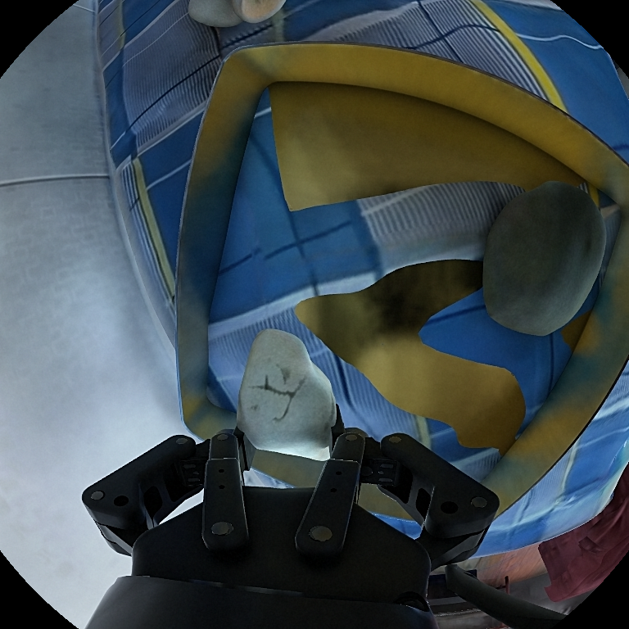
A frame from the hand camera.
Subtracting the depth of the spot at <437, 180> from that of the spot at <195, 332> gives fifty-one millimetres.
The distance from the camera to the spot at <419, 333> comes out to one hundred seventy-one millimetres.
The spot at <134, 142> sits one hundred seventy-three millimetres from the camera.
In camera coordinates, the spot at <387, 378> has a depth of one hundred eighty-eight millimetres.
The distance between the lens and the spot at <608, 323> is one hundred four millimetres.
